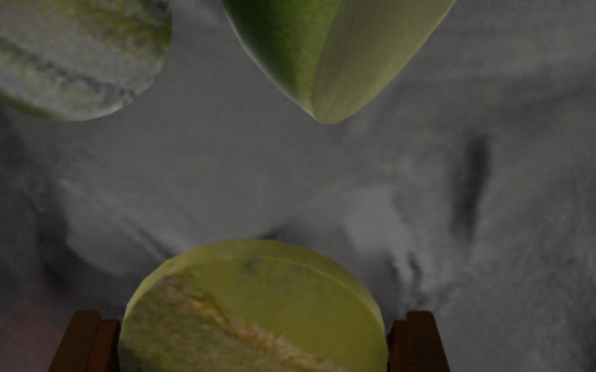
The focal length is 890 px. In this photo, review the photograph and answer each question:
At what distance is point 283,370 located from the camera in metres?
0.141

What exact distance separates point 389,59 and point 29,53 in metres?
0.062

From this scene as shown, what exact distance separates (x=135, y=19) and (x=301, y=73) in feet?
0.146

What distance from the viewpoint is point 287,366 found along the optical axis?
0.140 meters

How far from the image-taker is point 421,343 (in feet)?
0.441

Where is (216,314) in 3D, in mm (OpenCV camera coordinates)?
(-12, 19, 134)

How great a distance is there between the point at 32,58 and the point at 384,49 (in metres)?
0.061

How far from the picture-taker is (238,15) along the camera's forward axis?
0.130m

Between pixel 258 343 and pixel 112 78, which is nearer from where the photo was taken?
pixel 258 343

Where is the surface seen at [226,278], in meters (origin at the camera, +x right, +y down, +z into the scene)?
(-0.010, 0.013, 0.131)

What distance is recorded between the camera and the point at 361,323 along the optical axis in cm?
13.5

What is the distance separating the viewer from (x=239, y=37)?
136 mm

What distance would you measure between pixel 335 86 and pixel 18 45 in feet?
0.189

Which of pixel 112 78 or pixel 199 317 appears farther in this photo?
pixel 112 78

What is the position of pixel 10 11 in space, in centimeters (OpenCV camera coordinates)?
(-4.8, -2.9, 15.0)

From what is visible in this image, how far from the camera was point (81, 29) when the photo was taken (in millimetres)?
155

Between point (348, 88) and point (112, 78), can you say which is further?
point (112, 78)

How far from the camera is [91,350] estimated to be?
0.134 meters

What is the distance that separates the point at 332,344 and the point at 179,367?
2.4cm

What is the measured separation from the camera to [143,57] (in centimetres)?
16.1

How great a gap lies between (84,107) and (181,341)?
5.0cm
